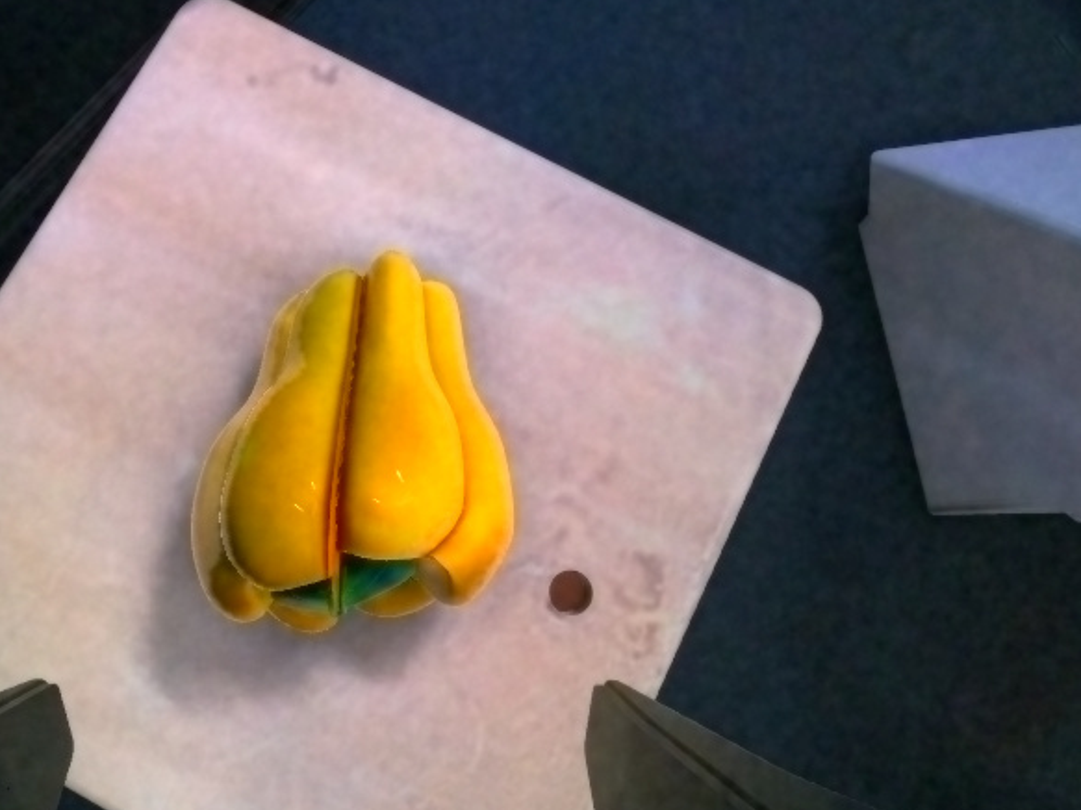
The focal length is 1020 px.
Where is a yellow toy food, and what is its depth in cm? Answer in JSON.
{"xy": [403, 434], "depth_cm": 15.0}
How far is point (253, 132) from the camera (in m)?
0.21
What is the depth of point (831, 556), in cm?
30.2
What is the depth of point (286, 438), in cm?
15.1
